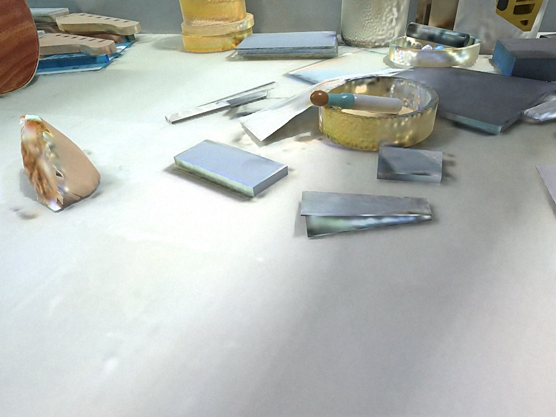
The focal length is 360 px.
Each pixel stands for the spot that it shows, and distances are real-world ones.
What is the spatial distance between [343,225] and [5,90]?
1.453 ft

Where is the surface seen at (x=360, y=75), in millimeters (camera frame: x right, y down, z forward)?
(67, -108, 295)

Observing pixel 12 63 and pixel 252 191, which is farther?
pixel 12 63

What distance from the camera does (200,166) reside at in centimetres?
24.2

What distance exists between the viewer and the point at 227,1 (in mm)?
480

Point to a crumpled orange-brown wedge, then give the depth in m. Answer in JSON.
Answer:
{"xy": [71, 181], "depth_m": 0.227}

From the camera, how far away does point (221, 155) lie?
0.252 metres

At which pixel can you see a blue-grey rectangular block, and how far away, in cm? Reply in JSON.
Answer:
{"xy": [261, 174], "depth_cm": 22.8}

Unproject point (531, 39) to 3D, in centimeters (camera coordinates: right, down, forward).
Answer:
(25.2, -16.8, 36.1)

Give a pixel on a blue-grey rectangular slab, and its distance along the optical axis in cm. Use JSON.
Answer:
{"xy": [268, 38], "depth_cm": 48.7}

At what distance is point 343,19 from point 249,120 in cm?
25.4

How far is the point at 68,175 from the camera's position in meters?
0.224

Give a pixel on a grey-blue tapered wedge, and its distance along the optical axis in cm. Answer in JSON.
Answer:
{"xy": [359, 209], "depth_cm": 19.1}

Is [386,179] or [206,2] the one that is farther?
[206,2]

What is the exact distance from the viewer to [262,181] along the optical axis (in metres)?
0.222

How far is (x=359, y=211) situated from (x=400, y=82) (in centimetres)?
16.0

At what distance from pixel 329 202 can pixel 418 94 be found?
148 mm

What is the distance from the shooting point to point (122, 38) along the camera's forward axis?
1.893 feet

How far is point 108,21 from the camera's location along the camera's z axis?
23.69 inches

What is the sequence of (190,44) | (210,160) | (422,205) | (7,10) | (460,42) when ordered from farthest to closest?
(190,44) > (7,10) > (460,42) > (210,160) > (422,205)

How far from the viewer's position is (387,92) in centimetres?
30.6
